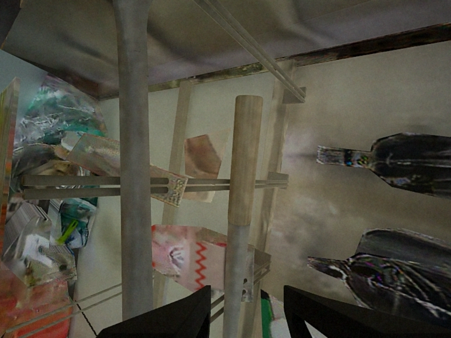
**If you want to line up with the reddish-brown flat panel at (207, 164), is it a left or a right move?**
Left

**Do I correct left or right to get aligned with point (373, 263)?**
Right

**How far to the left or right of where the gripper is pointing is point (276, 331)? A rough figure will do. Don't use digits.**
Right: five centimetres

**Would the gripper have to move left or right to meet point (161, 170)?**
Left

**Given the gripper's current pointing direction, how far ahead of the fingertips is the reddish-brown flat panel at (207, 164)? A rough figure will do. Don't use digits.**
Fourteen centimetres

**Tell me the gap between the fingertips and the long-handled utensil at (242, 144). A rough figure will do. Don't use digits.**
Eleven centimetres

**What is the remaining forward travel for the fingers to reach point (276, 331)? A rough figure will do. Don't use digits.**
Fifteen centimetres

